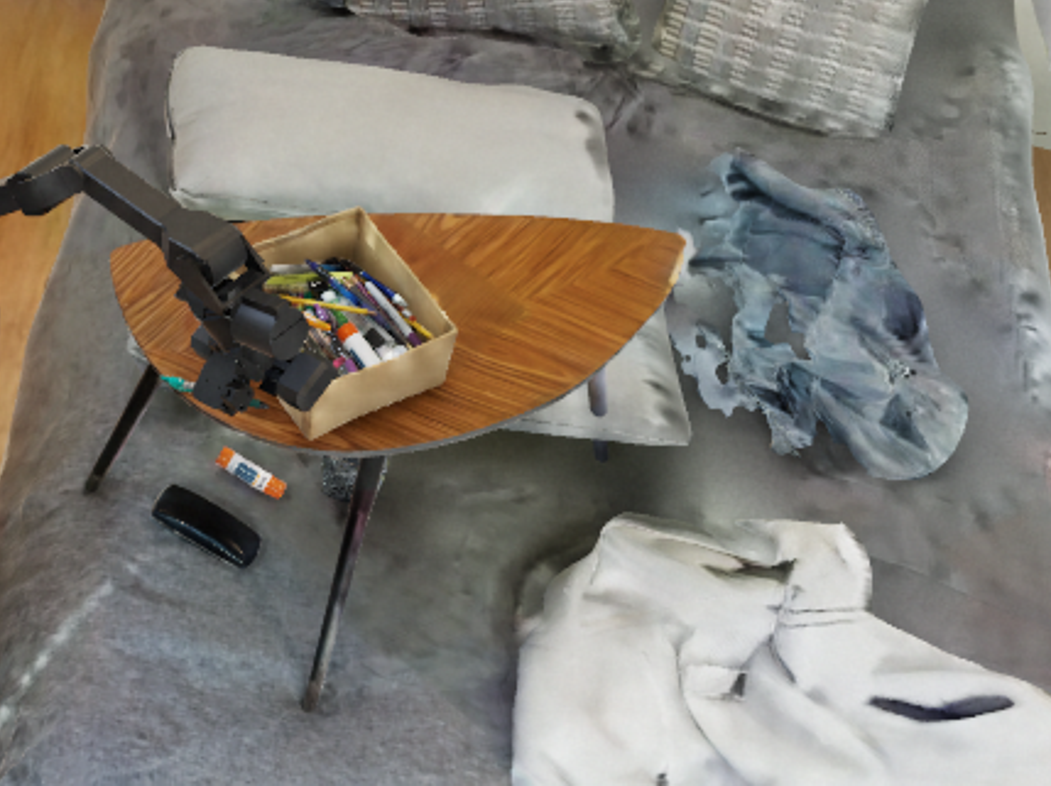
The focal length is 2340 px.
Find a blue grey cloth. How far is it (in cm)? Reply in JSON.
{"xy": [870, 407], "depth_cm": 353.0}
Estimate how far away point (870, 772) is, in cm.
306.1
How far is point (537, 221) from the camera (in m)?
3.120
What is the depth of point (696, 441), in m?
3.485
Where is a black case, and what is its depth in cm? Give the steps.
Position in the image: (182, 525)
Opposite edges: (154, 500), (259, 553)
Span in pixels = √((259 - 154)² + (553 - 500)²) = 118 px
Physical span ≈ 16.2 cm
Distance = focal length · physical span / span in pixels = 2340 · 16.2 / 118 = 321.3 cm
